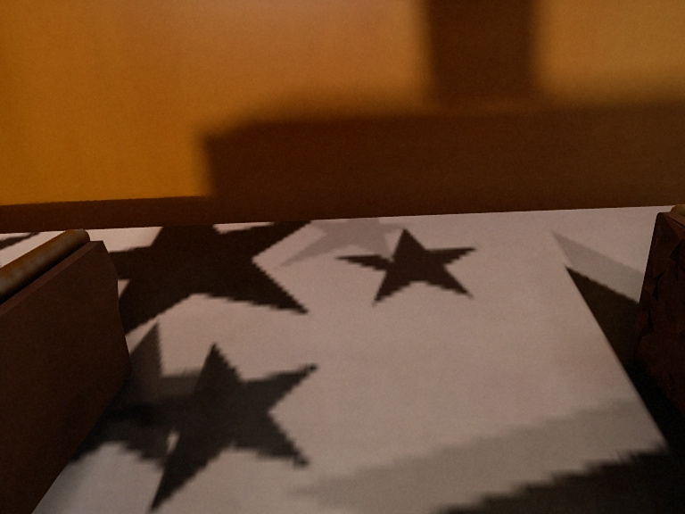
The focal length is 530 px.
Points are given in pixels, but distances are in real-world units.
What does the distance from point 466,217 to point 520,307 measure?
0.036 metres

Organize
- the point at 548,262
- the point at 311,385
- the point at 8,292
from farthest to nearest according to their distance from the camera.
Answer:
1. the point at 548,262
2. the point at 311,385
3. the point at 8,292

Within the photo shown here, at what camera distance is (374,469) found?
74 mm

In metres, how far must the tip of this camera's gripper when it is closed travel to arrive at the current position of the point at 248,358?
0.026

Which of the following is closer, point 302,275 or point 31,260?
point 31,260

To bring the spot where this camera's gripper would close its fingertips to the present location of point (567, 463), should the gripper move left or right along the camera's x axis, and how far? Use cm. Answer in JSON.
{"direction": "right", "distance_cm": 2.6}

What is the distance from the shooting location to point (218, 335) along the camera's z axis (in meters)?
0.100

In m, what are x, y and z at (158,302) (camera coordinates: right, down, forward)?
(-0.038, 0.009, 0.110)

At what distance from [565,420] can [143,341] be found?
74 millimetres

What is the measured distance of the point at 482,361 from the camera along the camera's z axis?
0.090 m

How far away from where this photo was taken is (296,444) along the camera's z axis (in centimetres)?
7.8

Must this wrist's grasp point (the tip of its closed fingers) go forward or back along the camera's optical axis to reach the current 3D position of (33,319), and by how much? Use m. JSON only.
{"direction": "back", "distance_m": 0.021}

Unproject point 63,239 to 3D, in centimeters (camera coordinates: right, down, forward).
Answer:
(-4.2, -0.3, 8.0)

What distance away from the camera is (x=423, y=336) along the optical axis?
0.315ft

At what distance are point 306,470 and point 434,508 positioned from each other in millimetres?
18

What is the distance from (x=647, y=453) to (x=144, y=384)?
78mm

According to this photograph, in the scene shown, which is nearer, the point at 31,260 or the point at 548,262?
the point at 31,260

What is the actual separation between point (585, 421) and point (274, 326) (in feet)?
0.180

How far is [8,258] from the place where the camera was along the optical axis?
0.422 feet

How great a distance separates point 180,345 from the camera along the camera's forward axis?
98 mm

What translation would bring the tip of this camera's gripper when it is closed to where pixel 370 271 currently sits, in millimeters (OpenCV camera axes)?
(1, -3, 27)

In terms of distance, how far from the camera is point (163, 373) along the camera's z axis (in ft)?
0.303

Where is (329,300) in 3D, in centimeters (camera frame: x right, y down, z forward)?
(-0.3, 0.9, 10.7)

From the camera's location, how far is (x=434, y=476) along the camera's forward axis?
0.238 feet

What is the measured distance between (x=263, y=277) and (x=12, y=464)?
0.200 ft

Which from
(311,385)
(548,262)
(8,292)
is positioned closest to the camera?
(8,292)

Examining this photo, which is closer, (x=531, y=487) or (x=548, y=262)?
(x=531, y=487)
